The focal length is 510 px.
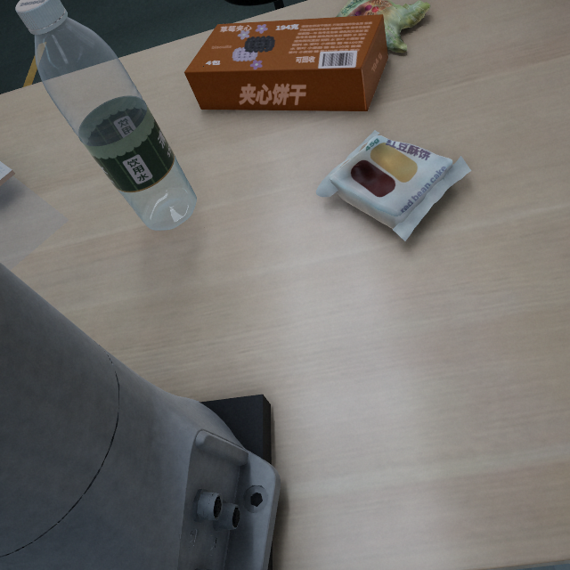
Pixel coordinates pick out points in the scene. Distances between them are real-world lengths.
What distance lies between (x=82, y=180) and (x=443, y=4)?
486 mm

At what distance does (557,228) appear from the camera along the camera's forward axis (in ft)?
1.341

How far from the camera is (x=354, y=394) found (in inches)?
14.79

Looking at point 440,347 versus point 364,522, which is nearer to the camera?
point 364,522

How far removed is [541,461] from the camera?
0.320 metres

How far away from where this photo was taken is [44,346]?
192mm

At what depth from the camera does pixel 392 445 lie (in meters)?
0.348

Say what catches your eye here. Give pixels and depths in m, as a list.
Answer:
- white packaged snack cake [404,184]: 0.433 m
- clear water bottle [91,77]: 0.381 m
- closed orange box [324,74]: 0.525 m

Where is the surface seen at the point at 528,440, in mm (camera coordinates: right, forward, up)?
(157, 329, -100)

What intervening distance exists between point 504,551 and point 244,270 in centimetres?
29.1

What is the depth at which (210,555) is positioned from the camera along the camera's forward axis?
0.954ft

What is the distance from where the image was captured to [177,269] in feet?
1.604

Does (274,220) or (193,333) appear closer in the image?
(193,333)

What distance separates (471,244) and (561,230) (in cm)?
6.9

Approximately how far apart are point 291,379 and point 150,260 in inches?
7.97

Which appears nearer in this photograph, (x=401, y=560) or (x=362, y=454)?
(x=401, y=560)

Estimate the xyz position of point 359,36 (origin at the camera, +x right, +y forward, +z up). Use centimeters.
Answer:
(7.8, 53.6, 26.1)

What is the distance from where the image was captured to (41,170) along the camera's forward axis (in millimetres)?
641
